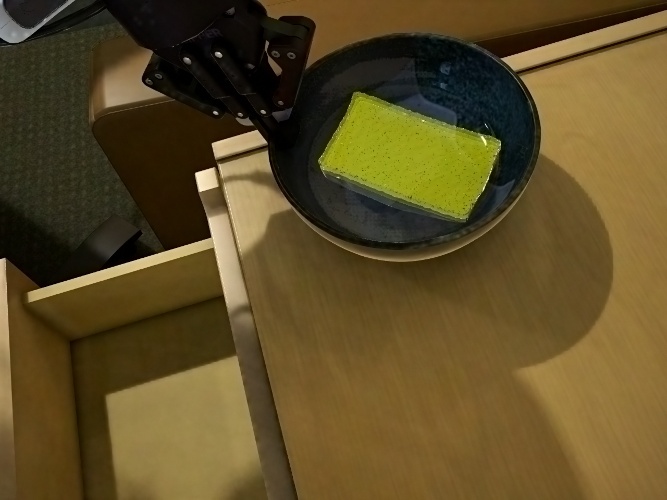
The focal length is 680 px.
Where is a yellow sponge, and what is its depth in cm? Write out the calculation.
Location: (364, 163)
Edges: (333, 134), (485, 186)
Apparent size = √((485 - 333)² + (186 - 134)²) = 161 px
True size ≈ 11.8 cm
Distance = focal length × true size / apparent size = 680 × 11.8 / 161 = 49.8 cm
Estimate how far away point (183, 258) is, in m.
0.623
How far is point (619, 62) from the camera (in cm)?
56.0
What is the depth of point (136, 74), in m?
0.656
